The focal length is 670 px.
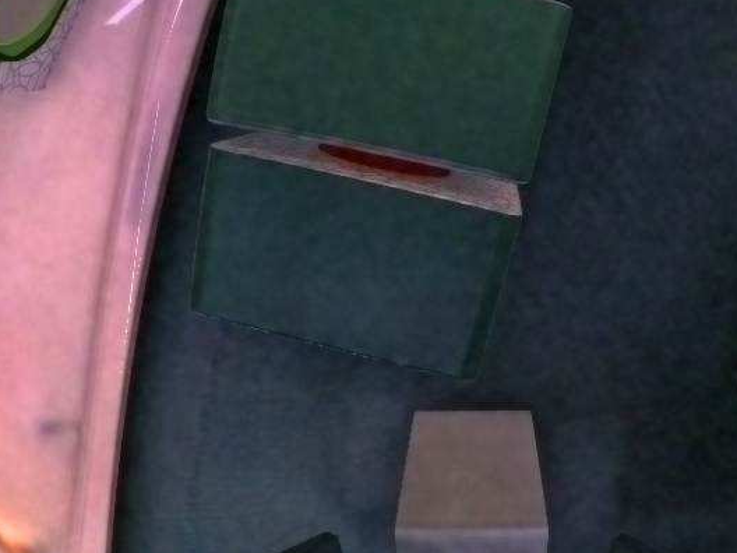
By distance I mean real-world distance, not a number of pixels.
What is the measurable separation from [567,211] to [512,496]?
0.047m

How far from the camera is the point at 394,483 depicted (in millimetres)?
128

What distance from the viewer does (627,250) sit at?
0.352ft

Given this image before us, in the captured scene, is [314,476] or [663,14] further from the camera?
[314,476]

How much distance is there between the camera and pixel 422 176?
8.3 cm

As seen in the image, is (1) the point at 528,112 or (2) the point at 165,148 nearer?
(1) the point at 528,112

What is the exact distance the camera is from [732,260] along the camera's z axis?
10.5cm

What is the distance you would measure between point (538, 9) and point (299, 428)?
0.090m

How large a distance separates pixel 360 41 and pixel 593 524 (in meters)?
0.105

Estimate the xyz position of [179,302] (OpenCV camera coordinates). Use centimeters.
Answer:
(-3.6, 0.5, 12.3)

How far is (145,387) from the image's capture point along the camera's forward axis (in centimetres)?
13.0

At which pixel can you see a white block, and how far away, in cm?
[455, 529], 8.6 cm

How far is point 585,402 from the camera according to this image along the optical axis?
11.7cm

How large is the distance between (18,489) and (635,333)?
0.143 meters

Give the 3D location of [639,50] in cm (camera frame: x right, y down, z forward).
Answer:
(4.3, -3.7, 9.8)

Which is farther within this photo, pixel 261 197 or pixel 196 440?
pixel 196 440

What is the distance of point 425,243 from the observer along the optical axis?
0.074 meters

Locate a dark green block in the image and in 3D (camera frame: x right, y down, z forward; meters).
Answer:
(451, 52), at (0.008, -0.024, 0.068)

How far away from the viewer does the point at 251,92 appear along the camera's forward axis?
7.2 centimetres
